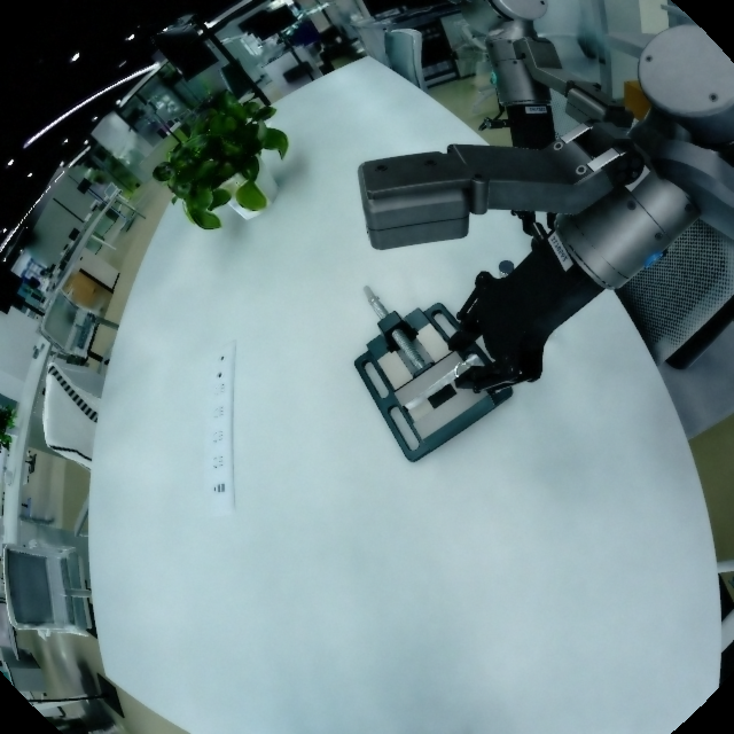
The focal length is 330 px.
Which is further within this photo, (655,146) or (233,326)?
(233,326)

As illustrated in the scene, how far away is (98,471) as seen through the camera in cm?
64.1

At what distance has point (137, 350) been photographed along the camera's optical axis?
752mm

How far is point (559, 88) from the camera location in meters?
0.163

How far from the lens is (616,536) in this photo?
0.223m

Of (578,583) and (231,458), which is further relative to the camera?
(231,458)

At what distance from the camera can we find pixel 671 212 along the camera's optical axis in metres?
0.092

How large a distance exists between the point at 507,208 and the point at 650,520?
12.74 inches

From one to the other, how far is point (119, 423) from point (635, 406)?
99.5 centimetres

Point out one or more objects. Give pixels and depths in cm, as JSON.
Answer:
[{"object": "bench vise", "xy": [429, 430], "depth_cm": 30.7}, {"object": "white power socket strip", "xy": [221, 418], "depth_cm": 49.3}, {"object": "green potted plant", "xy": [243, 180], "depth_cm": 63.3}]

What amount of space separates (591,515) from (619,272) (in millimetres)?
240

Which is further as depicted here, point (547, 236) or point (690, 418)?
point (690, 418)

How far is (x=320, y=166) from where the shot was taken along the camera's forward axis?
0.709 m

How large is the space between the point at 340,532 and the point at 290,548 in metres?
0.075

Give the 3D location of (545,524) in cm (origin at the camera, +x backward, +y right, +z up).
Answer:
(-26.1, 17.4, -15.3)

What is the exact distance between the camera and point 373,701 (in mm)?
236

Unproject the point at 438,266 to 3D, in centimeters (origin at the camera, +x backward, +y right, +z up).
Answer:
(-43.5, 10.0, 14.0)

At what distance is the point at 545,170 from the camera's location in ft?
0.345
